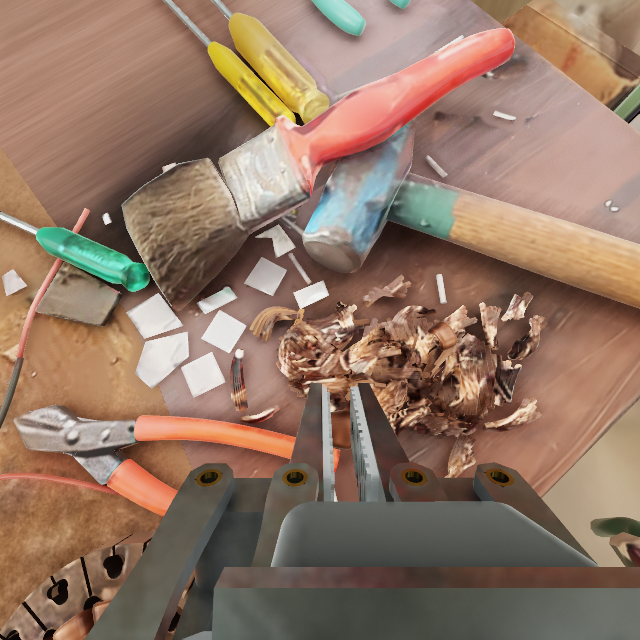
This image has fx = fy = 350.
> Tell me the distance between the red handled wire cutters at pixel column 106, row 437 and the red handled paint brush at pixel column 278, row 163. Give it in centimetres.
Approx. 17.0 cm.
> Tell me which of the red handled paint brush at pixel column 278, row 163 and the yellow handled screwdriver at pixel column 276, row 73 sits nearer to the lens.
The red handled paint brush.
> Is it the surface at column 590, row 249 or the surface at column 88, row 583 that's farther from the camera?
The surface at column 590, row 249.
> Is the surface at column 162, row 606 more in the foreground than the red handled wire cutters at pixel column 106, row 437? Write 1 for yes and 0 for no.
1
